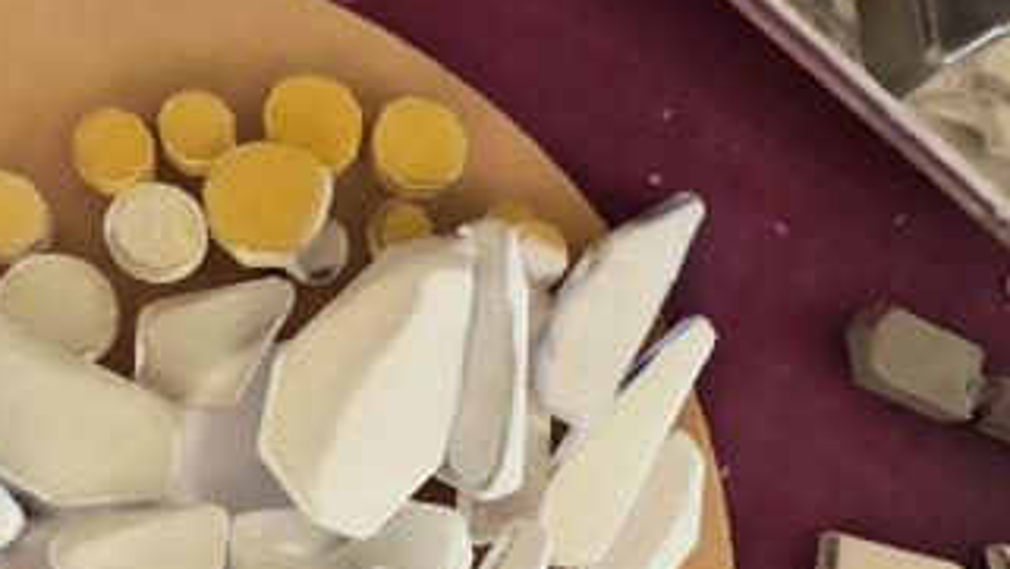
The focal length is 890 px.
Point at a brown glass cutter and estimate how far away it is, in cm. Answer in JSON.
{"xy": [992, 403], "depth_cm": 16.3}
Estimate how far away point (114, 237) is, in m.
0.125
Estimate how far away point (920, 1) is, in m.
0.147
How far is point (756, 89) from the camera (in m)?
0.171
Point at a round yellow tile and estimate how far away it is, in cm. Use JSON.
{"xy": [243, 183], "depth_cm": 12.6}
